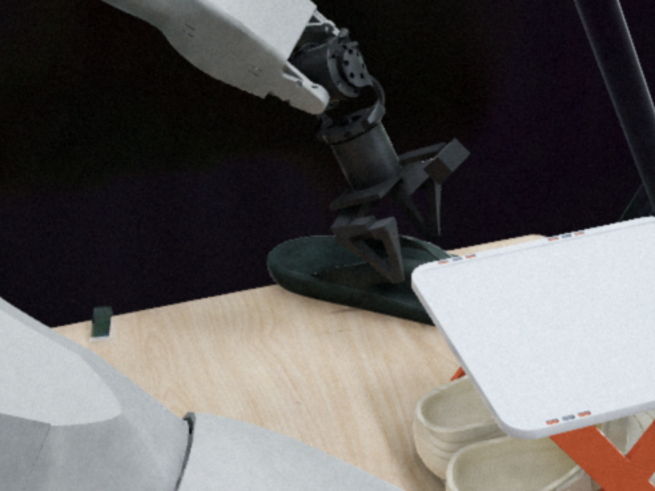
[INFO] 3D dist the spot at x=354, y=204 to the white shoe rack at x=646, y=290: 0.33 metres
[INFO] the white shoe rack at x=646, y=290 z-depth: 1.11 metres
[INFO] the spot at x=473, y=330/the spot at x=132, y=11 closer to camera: the spot at x=473, y=330
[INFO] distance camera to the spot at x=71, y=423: 0.50 metres
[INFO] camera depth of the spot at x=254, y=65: 1.26 metres
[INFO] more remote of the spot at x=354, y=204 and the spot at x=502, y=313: the spot at x=354, y=204
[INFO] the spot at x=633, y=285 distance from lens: 1.11 metres
